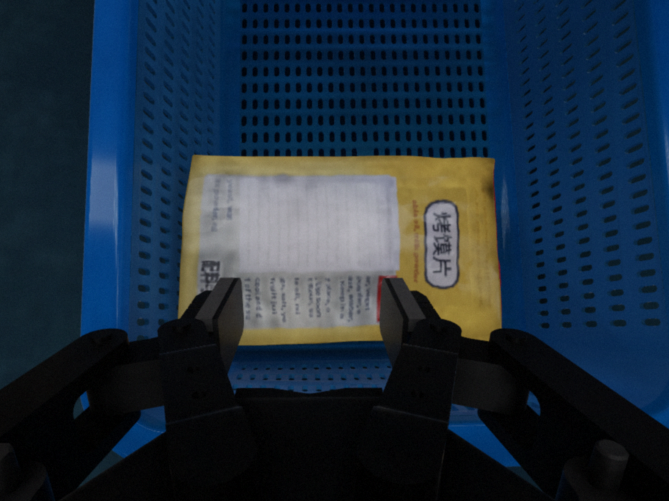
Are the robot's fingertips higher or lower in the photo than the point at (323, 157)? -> Lower.
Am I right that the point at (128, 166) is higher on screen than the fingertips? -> Yes.
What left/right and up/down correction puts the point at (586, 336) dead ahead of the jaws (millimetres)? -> Right by 146 millimeters and down by 45 millimeters.
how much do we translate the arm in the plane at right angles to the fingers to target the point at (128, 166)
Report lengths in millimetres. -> Left by 80 millimeters and up by 44 millimeters.
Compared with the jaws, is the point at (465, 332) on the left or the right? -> Right.
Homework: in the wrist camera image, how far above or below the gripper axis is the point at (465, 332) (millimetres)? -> Down by 37 millimeters.
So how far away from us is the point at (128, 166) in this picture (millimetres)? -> Approx. 187 millimeters.
